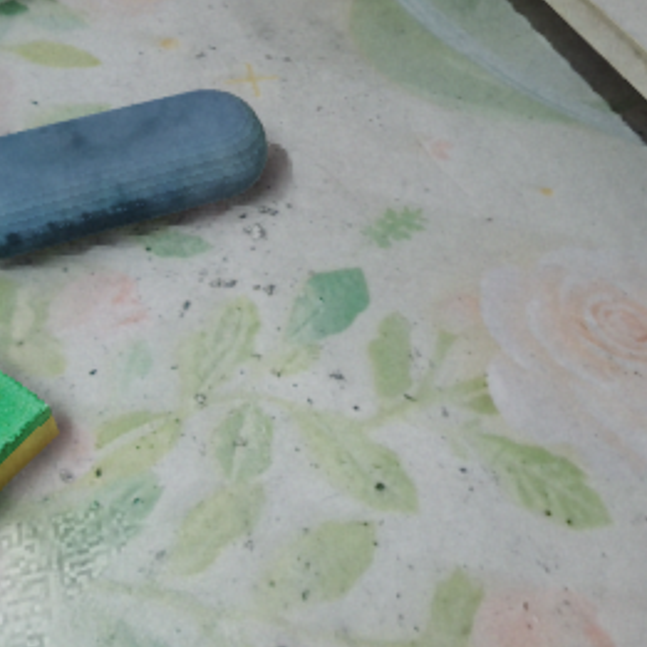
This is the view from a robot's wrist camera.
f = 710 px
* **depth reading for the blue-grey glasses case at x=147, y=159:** 32.0cm.
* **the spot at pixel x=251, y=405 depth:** 28.5cm.
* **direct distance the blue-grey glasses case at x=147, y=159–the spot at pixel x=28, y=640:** 20.7cm.
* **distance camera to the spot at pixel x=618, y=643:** 24.2cm.
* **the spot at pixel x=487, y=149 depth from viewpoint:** 40.1cm.
